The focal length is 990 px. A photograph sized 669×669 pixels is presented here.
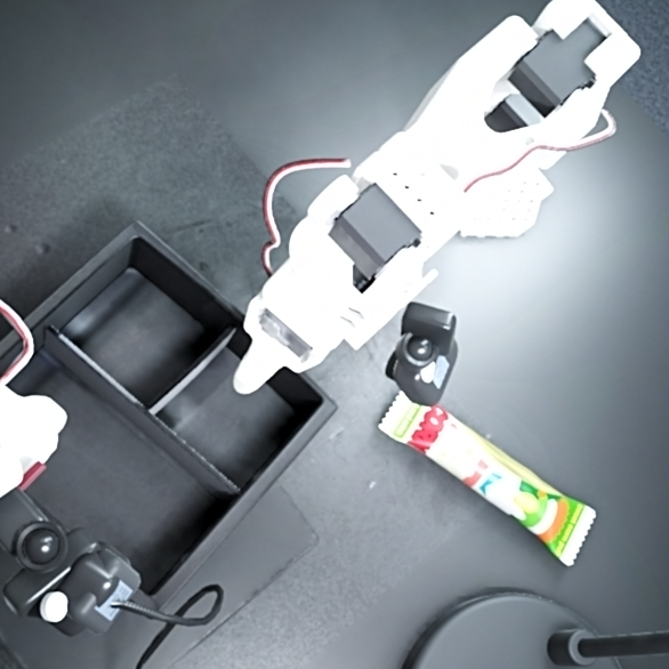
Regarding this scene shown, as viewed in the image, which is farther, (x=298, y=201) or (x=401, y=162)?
(x=298, y=201)

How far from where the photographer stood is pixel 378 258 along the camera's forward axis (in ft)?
1.453

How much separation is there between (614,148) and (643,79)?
3.721ft

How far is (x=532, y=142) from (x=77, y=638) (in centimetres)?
37.1

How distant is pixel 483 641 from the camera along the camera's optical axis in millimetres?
608

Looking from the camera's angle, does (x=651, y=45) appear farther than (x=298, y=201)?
Yes

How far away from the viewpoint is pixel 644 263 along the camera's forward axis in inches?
30.15

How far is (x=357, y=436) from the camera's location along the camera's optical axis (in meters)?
0.651

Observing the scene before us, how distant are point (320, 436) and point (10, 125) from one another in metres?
0.289

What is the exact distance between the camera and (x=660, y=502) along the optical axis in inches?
27.62

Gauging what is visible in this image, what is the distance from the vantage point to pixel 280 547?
0.613 metres

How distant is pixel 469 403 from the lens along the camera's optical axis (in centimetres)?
68.3

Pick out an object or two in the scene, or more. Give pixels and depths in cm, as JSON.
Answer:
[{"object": "snack bar", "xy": [433, 430], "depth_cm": 64.4}]

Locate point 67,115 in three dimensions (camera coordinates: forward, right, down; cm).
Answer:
(66.4, -17.9, -14.7)

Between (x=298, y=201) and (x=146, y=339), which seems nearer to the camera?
(x=146, y=339)

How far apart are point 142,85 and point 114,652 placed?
1.237 ft

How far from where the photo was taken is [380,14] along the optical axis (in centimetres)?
76.8

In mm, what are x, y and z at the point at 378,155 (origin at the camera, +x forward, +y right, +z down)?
(453, 20, -82)
